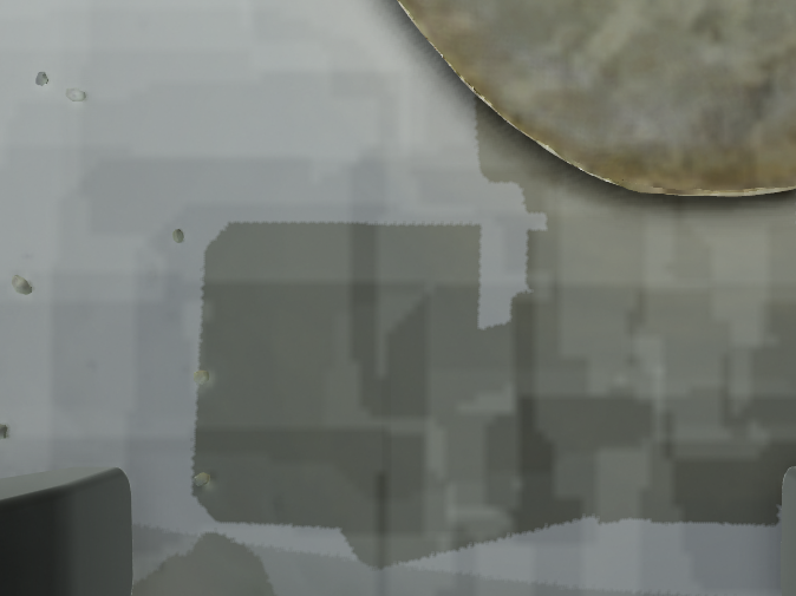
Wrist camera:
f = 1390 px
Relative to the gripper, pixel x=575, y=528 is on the right.
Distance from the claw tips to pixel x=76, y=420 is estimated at 0.07 m.
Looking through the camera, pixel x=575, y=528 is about 0.15 m away.
